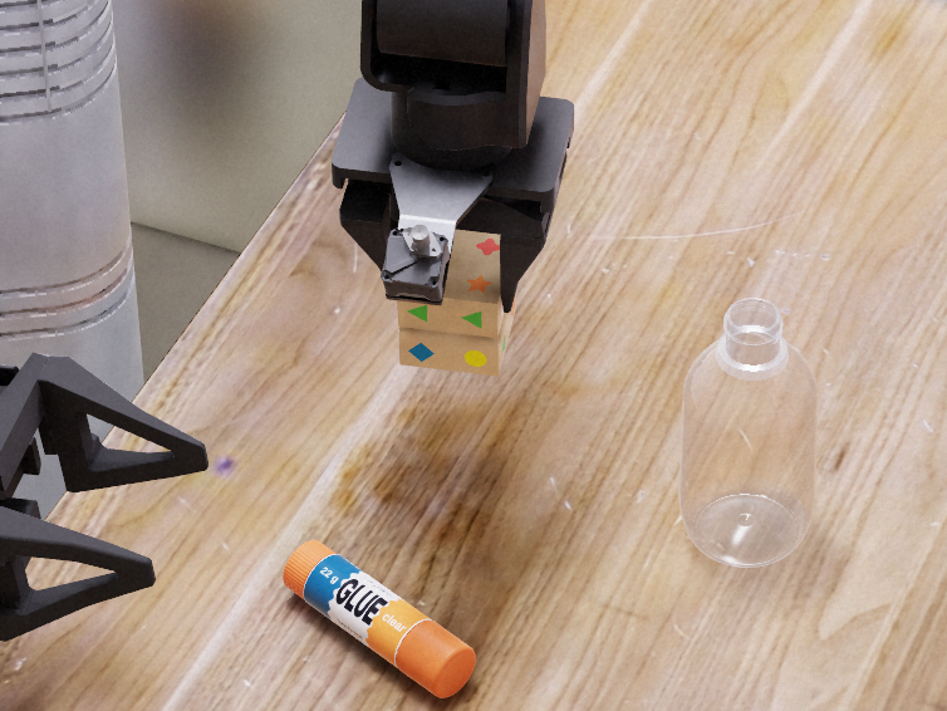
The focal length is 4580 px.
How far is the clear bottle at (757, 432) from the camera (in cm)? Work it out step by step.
Actual span ≈ 6.3 cm
Edges: (680, 431), (817, 433)
Span in the image = √((817 − 680)² + (433 − 431)²) = 137 px
Distance = focal length × actual span / span in the image = 4580 × 6.3 / 137 = 210.6 cm
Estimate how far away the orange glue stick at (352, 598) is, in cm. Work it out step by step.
Actual span ≈ 2.7 cm
Edges: (335, 624), (369, 576)
Span in the image = √((369 − 335)² + (624 − 576)²) = 59 px
Distance = focal length × actual span / span in the image = 4580 × 2.7 / 59 = 209.6 cm
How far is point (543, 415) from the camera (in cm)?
222.3
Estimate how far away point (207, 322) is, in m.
2.270
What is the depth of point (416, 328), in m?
2.135
